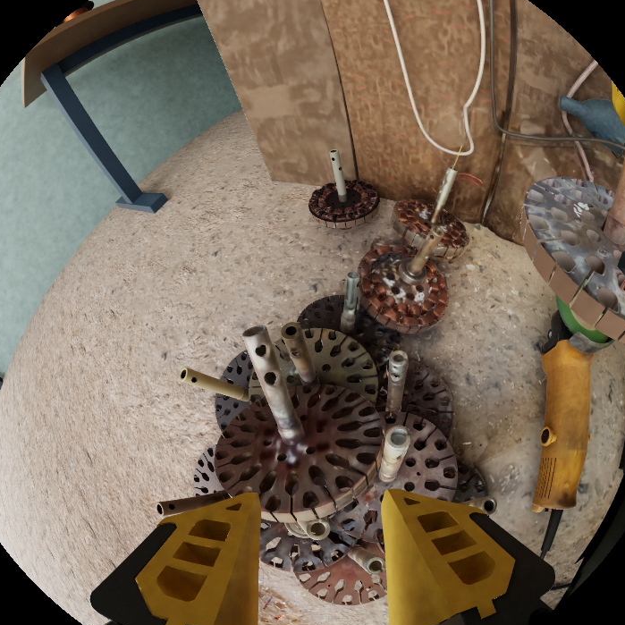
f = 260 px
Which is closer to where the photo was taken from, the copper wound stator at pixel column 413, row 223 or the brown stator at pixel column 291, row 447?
The brown stator.

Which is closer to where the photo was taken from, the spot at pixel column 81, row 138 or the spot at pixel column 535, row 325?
The spot at pixel column 535, row 325.

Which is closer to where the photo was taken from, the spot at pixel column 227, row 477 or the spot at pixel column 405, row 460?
The spot at pixel column 227, row 477.

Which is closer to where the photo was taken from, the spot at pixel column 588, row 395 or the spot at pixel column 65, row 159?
The spot at pixel column 588, row 395.

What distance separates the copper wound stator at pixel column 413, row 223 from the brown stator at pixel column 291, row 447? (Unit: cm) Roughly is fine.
34cm.

